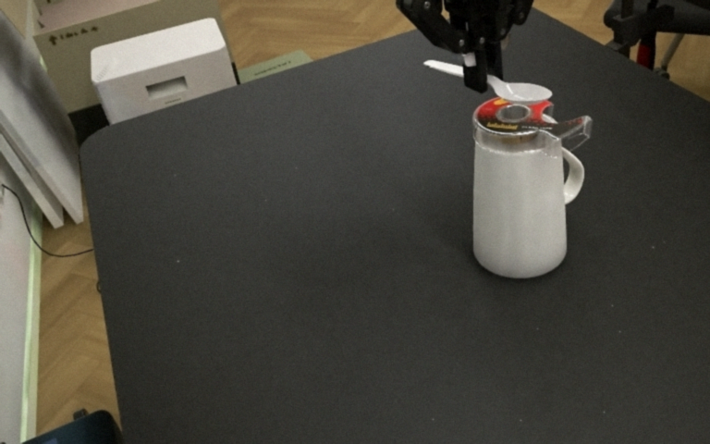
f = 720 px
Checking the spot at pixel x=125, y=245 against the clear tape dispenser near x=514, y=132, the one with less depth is the clear tape dispenser near x=514, y=132.
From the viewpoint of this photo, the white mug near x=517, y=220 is 604 mm away.
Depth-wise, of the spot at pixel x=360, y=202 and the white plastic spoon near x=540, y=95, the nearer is the white plastic spoon near x=540, y=95.
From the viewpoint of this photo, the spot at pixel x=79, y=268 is 2002 mm away.
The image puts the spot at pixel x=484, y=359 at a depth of 576 mm.
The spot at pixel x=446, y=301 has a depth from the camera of 634 mm.
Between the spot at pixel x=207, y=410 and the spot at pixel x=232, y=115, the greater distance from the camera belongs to the spot at pixel x=232, y=115.
